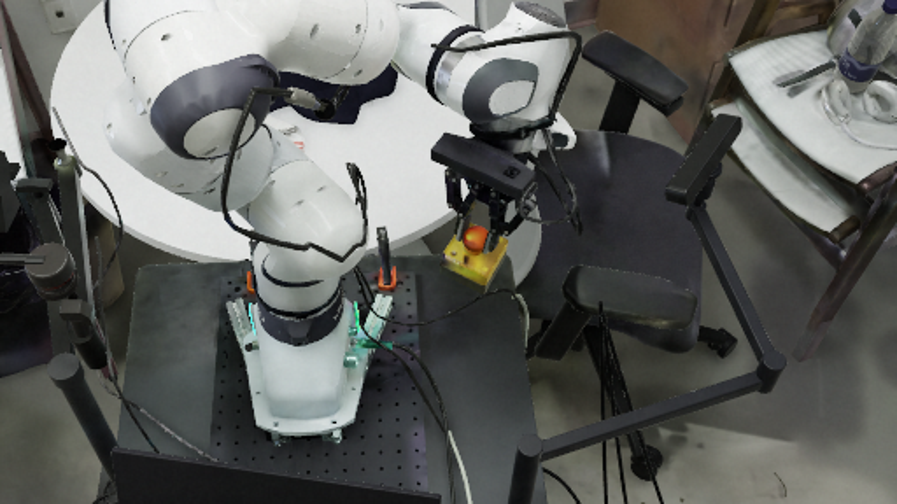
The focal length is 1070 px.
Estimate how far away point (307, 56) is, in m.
1.025
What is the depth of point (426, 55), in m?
1.276
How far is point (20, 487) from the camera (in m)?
2.337
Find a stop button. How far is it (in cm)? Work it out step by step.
Position in the image: (475, 270)
Edges: (448, 243), (499, 269)
Size in the image = sqrt((499 - 448)^2 + (269 - 243)^2) = 57 px
True size: about 8.1 cm
Depth = focal length * true size / size in the image = 1070 * 8.1 / 57 = 152.1 cm
